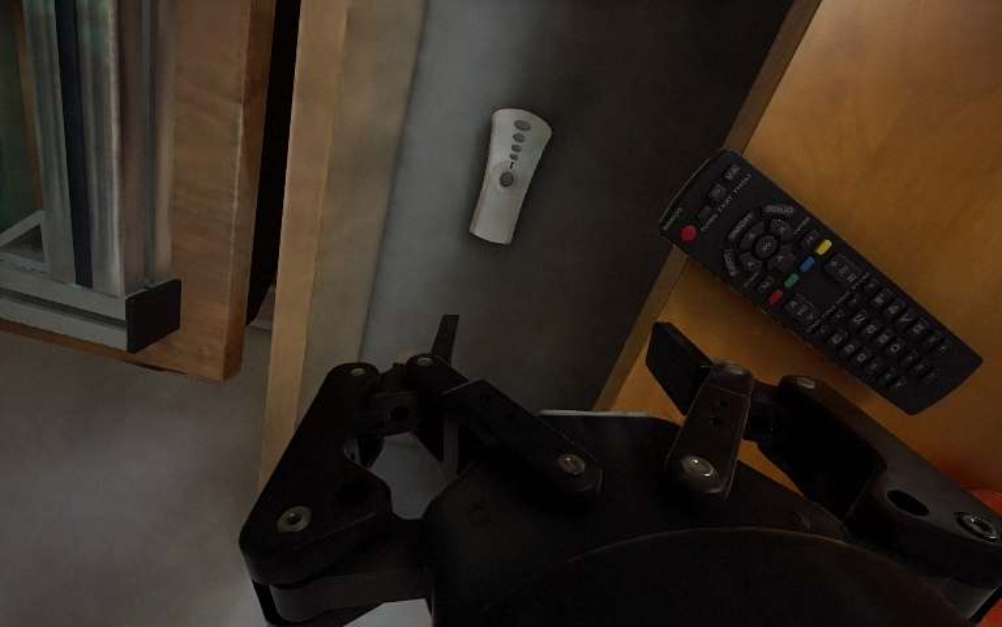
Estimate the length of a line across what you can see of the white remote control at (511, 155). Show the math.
True size ~ 13.1 cm
Edge pixels: (484, 238), (526, 111)
Apparent size = sqrt((526 - 484)**2 + (238 - 111)**2) = 134 px
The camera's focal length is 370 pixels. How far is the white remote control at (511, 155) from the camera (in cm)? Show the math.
Distance = focal length * true size / apparent size = 370 * 13.1 / 134 = 36.2 cm
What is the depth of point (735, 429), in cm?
8.5
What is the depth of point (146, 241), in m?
0.230
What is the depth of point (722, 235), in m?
0.185
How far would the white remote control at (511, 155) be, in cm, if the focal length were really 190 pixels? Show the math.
Distance = focal length * true size / apparent size = 190 * 13.1 / 134 = 18.6 cm
